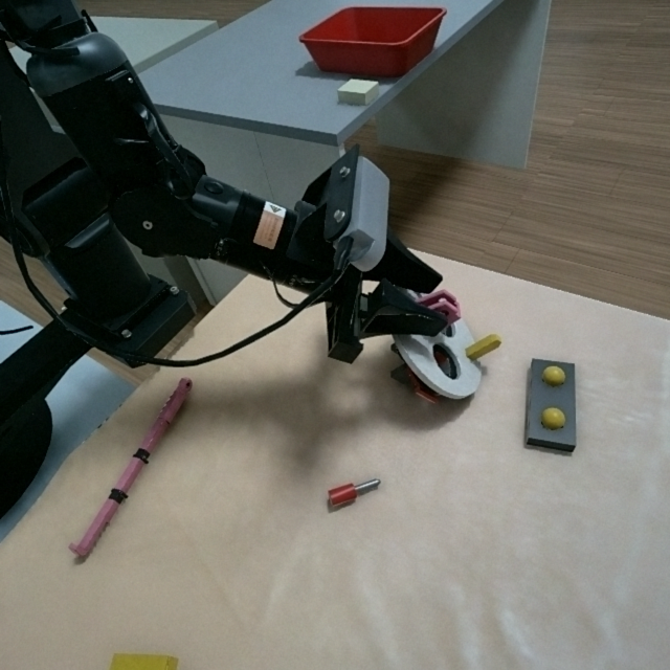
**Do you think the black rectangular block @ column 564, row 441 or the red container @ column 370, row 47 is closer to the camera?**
the black rectangular block

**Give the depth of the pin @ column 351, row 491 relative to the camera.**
about 38.1 cm

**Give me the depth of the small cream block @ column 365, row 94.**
about 86.5 cm

